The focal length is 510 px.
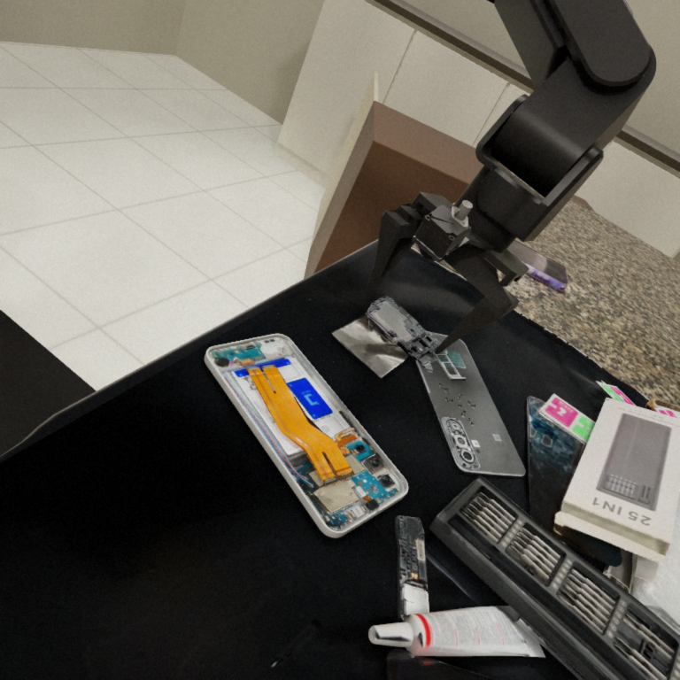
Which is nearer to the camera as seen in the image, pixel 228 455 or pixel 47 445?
pixel 47 445

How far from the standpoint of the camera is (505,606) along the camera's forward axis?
0.313 metres

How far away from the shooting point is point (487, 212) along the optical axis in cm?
38.5

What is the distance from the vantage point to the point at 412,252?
0.651 metres

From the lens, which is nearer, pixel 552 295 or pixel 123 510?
pixel 123 510

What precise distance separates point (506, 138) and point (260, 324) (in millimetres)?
238

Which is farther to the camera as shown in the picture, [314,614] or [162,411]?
[162,411]

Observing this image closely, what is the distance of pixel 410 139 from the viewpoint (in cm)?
159.7

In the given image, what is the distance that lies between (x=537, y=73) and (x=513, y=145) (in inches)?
3.35

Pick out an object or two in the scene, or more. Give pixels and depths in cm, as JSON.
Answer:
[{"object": "opened white phone", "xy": [363, 452], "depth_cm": 36.0}, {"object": "white screwdriver box", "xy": [601, 506], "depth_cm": 37.4}, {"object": "grey board shield", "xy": [376, 343], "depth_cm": 45.8}, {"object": "white glue tube", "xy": [490, 629], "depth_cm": 28.7}, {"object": "grey screwdriver bit case", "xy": [517, 582], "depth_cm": 31.6}, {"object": "grey phone back cover", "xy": [470, 447], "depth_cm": 41.2}]

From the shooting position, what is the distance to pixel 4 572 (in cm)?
22.9

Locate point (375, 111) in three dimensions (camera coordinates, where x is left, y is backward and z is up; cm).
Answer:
(-11.8, -169.3, 75.5)

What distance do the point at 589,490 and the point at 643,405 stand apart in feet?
0.793

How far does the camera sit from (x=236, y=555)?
0.277 m

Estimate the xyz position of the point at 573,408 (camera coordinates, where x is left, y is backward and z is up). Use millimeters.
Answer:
(-227, -499, -67)

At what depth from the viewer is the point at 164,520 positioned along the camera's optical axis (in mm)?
275

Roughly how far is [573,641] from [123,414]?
0.290 metres

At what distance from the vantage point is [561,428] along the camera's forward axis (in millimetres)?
474
